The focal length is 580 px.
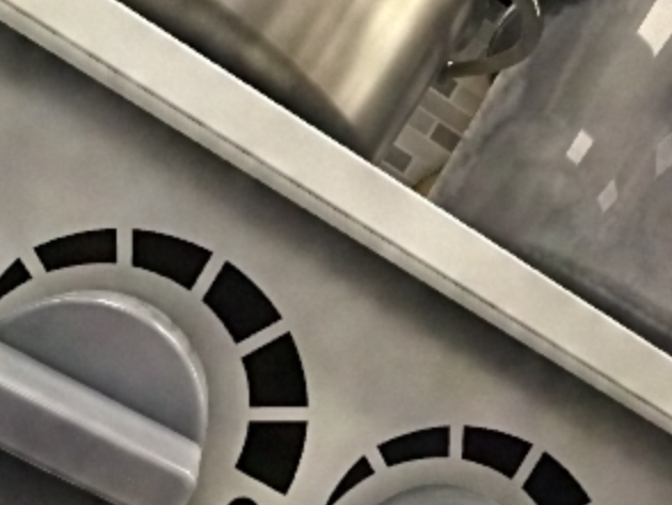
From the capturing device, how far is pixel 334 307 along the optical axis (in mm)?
107

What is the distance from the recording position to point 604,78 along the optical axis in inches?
5.76

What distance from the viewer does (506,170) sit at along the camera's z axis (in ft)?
0.502

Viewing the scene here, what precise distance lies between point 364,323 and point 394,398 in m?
0.015

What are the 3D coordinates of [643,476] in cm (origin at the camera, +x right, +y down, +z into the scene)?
(6.0, 4.5, 11.9)

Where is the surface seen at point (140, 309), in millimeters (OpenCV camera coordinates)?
(-31, 9, 89)

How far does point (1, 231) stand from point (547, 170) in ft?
0.390

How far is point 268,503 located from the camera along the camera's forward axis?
0.344 feet

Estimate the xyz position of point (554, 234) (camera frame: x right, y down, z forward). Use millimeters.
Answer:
(49, -4, 138)

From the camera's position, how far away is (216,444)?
0.337 feet

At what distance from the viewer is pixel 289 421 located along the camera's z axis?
10.5 cm

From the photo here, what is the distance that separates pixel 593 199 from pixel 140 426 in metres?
0.108

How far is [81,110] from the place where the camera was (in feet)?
0.320

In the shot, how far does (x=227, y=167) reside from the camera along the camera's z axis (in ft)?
0.336

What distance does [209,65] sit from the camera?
8.7cm
